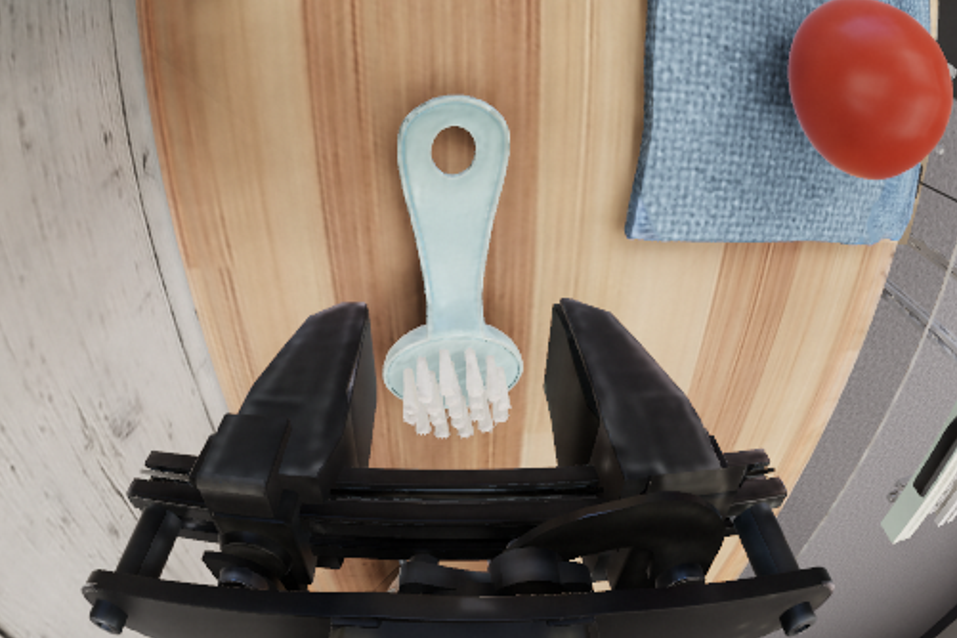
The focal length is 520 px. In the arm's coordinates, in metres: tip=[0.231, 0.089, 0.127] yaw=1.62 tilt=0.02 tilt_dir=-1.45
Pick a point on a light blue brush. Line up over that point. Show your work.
Light blue brush: pixel (476, 354)
Spot straight below the gripper: (460, 263)
Gap right in the image: about 0.005 m
Gap up in the image: about -0.023 m
Image right, in the arm's axes = (cos(yaw), sin(yaw)) = (cos(1.62), sin(1.62)) = (-0.049, 0.999)
Image up, in the arm's axes = (-sin(yaw), cos(yaw)) = (-0.999, -0.049)
Move = gap right * image right + gap up * image up = 0.005 * (-0.049, 0.999) + (-0.023) * (-0.999, -0.049) = (0.023, 0.006) m
Goal = tip + move = (0.231, 0.089) + (0.023, 0.006) = (0.254, 0.095) m
Length of the move = sqrt(0.023^2 + 0.006^2) = 0.024 m
Lined up before moving (within 0.02 m)? 0.024 >= 0.02, so no
